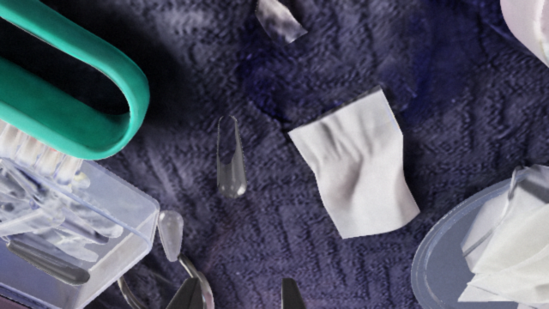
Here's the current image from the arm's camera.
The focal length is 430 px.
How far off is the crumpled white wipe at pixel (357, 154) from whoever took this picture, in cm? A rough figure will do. 15 centimetres.
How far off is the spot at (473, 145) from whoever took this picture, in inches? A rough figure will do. 6 inches.
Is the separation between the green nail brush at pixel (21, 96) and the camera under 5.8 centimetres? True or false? False.
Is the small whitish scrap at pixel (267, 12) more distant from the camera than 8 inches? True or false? False.
